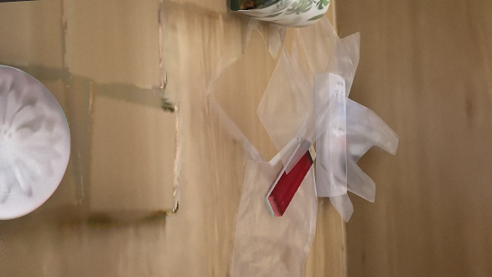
[request] What is the depth gap between the gripper fingertips and pixel [291, 171], along the approach direction only? Reply in plain English.
[reply] Pixel [291, 171]: 25 centimetres.
[request] How much further along its pointing direction must the tool tip go to reach the level of pixel [63, 154]? Reply in plain English.
[reply] 5 centimetres along the approach axis.
[request] How far apart are the jaw tips and pixel [318, 17]? Reply in plain English.
[reply] approx 28 centimetres
[request] how far should the hand go to the side and up or down to be in front of pixel [291, 171]
Reply in plain English.
[reply] Move 10 centimetres to the right and 3 centimetres down to align with pixel [291, 171].
